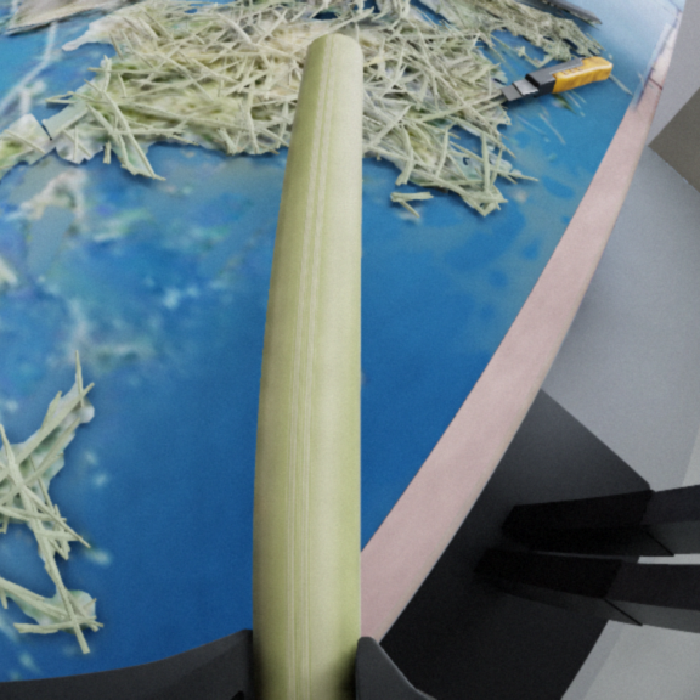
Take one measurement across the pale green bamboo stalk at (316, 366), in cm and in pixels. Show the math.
Real size ≈ 2.1 cm
Edges: (261, 366), (360, 367)
Size in pixels = √((360 - 261)² + (367 - 366)²) = 99 px
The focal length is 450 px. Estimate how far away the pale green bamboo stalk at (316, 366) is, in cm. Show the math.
Distance from the camera = focal length × real size / size in pixels = 450 × 2.1 / 99 = 9.5 cm
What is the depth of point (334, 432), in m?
0.082
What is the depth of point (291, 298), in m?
0.091
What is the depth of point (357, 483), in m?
0.085
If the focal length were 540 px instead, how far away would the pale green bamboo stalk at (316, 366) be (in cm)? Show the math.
Distance from the camera = focal length × real size / size in pixels = 540 × 2.1 / 99 = 11.5 cm
